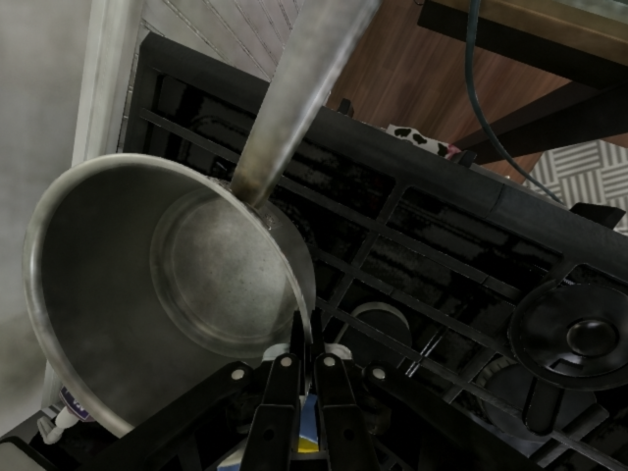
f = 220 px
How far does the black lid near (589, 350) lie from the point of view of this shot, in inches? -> The black lid near (589, 350) sits about 7.4 inches away.
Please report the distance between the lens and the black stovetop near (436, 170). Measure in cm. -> Somewhere near 19.3 centimetres.
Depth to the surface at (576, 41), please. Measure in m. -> Estimated at 0.240 metres.
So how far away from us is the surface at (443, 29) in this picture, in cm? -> About 30.8 centimetres.
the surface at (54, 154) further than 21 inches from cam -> no
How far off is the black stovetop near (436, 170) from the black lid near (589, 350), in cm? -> Best guess: 19.2 centimetres.
